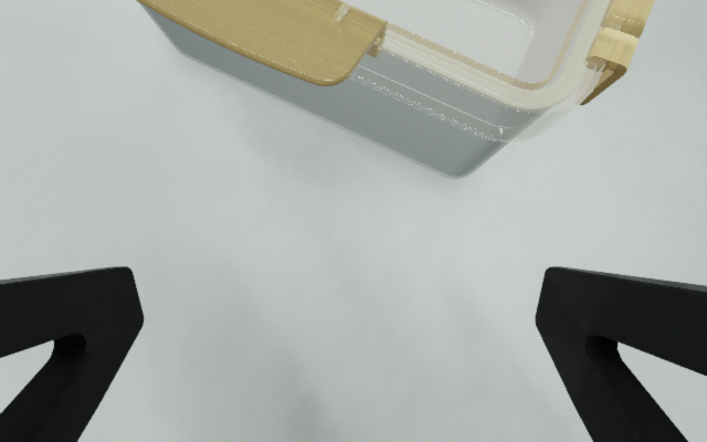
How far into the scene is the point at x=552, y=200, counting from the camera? 15.4 centimeters
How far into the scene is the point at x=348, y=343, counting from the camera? 14.3 centimeters
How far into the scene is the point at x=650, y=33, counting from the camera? 17.0 centimeters
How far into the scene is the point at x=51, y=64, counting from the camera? 16.5 centimeters
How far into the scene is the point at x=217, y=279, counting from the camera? 14.7 centimeters
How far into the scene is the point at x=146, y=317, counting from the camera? 14.4 centimeters
